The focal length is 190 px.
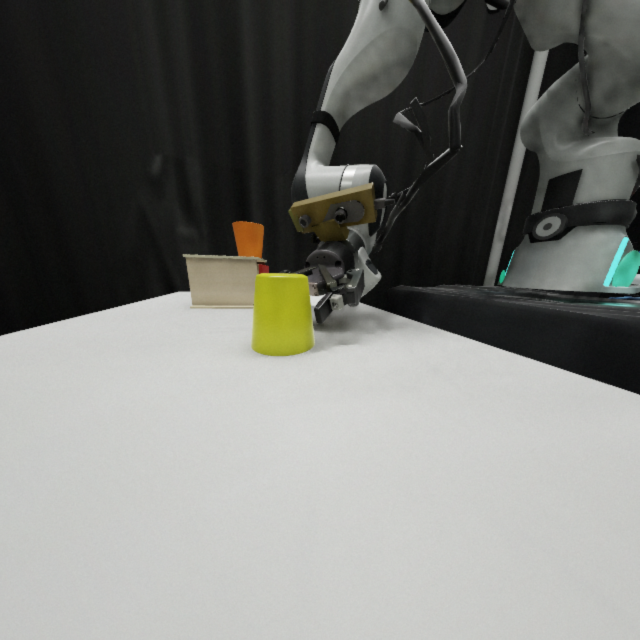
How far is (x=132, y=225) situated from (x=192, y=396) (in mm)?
1067

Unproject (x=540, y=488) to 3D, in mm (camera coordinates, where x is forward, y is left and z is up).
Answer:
(81, -95, -72)

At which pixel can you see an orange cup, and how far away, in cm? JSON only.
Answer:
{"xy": [250, 238], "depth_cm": 46.9}

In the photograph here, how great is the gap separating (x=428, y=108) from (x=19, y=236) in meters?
1.938

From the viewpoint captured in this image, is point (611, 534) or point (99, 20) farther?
point (99, 20)

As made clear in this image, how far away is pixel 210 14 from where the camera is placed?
2.360ft

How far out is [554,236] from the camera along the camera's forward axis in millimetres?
335

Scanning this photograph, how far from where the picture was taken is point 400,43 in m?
0.279

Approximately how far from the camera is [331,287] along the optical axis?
9.15 inches

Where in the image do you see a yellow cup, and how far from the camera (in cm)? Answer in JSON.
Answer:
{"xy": [281, 330], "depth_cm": 19.5}

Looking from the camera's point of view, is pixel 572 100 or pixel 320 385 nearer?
pixel 320 385

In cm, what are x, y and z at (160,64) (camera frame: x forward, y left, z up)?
(71.2, 60.2, 96.4)

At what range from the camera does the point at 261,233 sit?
1.599 feet

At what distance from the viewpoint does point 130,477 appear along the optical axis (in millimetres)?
81

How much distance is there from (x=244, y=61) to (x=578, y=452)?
139.0 centimetres

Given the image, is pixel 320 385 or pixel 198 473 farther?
pixel 320 385

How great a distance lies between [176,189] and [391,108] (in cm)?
109.5

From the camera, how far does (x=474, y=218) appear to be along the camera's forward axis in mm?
1221

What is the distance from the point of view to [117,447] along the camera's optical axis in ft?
0.309
